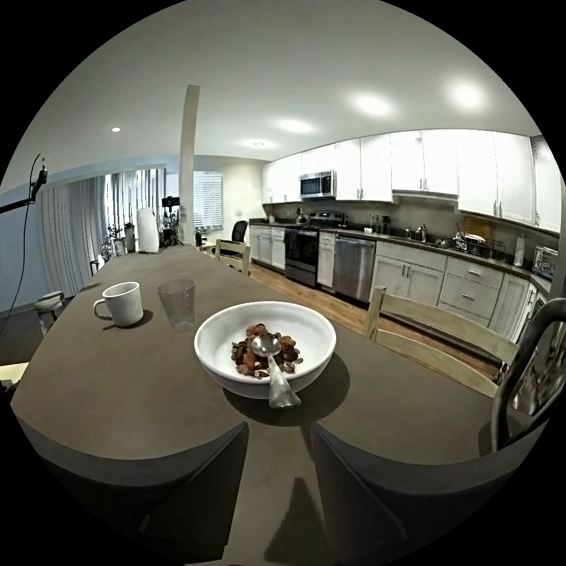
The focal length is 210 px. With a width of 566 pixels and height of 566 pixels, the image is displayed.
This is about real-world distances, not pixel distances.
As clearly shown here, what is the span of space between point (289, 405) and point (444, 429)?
0.664 ft

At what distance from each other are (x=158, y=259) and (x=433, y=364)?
1263 mm

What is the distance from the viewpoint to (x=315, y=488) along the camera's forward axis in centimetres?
11.0

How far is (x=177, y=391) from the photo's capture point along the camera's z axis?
0.699ft

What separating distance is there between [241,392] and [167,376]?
0.470 feet

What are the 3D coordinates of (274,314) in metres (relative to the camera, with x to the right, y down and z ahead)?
(-0.013, 0.047, 0.306)

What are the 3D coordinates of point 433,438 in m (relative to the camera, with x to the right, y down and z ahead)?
(0.161, 0.165, 0.132)

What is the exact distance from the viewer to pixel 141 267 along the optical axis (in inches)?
32.33

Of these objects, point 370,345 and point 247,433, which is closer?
point 247,433

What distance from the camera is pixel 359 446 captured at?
0.147 meters

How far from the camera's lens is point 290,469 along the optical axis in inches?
5.13

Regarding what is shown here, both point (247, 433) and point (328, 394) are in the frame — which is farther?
point (328, 394)

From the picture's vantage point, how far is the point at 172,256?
40.87 inches

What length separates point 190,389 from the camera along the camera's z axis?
0.220 metres

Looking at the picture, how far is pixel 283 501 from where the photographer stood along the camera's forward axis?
0.099 metres

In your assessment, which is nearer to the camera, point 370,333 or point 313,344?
point 313,344

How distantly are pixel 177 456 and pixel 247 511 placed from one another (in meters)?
0.139
